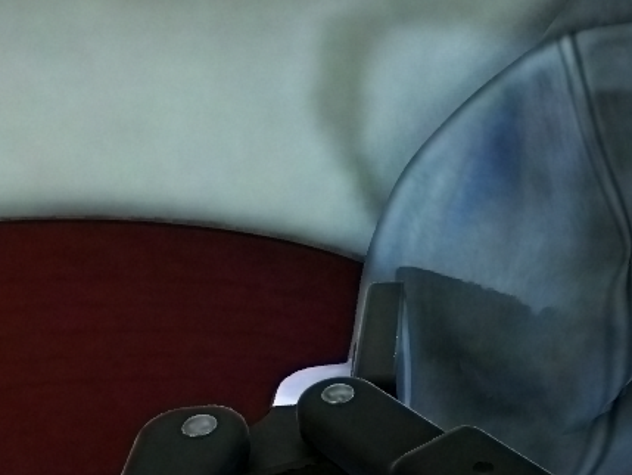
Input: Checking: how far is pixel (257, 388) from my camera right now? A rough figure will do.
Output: approximately 19 centimetres
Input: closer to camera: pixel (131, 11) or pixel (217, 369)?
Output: pixel (131, 11)
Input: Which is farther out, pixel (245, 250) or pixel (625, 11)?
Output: pixel (245, 250)
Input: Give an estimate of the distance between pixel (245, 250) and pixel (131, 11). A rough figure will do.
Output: approximately 5 centimetres
